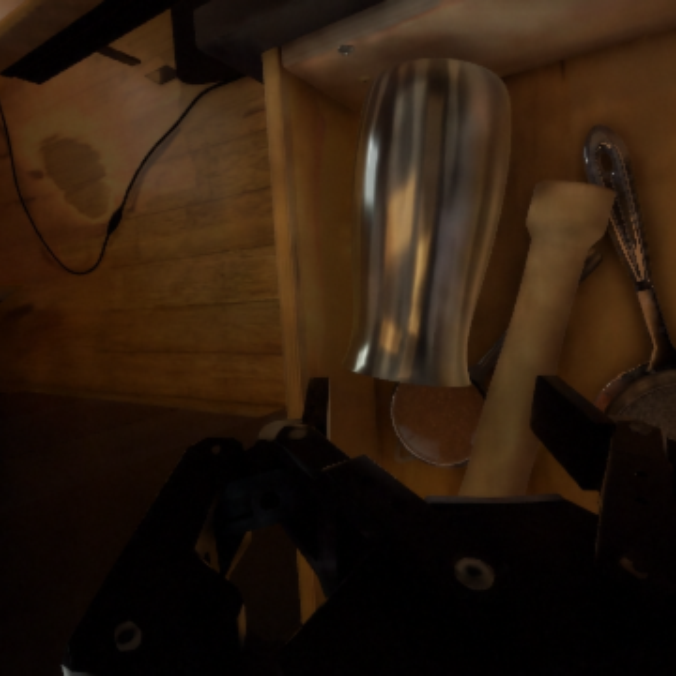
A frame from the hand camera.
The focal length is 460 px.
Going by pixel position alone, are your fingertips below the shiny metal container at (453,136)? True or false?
true

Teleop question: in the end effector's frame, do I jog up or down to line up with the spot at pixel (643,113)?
up

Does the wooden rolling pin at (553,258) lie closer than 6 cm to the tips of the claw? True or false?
false

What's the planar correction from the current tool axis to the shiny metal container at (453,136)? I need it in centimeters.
right by 2.1 cm; up by 9.6 cm

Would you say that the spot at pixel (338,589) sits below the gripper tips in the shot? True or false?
true

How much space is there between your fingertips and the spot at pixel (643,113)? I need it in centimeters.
about 19.7 cm

